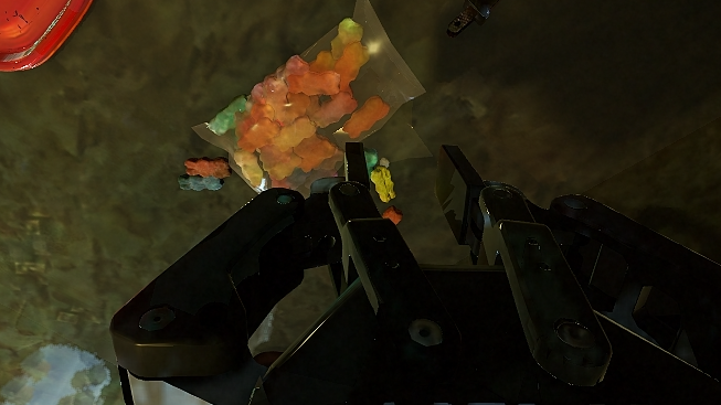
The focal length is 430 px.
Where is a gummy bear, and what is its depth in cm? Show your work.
Location: (210, 183)
Endpoints: (177, 180), (223, 184)
Size in the image = √((223 - 177)² + (184 - 180)²) = 46 px
Real size ≈ 3.2 cm
Depth = focal length × real size / size in the image = 430 × 3.2 / 46 = 29.9 cm
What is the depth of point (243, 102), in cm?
26.1
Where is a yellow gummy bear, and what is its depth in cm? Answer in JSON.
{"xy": [382, 174], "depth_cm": 29.2}
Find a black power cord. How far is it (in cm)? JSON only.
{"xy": [478, 7], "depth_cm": 22.3}
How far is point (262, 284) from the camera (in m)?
0.12
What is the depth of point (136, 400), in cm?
7.9
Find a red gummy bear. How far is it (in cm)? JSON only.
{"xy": [200, 168], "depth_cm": 29.7}
